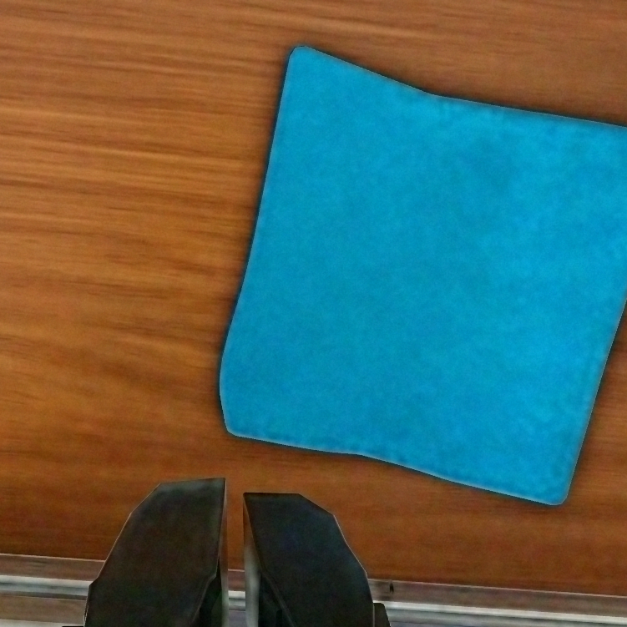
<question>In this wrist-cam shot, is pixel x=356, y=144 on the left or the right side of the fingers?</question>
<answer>right</answer>
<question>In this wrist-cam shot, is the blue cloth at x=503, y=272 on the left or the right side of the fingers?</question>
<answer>right</answer>
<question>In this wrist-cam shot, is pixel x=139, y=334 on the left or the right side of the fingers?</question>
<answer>left</answer>
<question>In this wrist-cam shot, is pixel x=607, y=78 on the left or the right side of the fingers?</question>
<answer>right</answer>
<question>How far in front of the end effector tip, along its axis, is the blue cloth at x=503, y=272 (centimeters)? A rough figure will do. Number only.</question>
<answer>11</answer>
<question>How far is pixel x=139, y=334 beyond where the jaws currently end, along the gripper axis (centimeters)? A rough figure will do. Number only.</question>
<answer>12</answer>
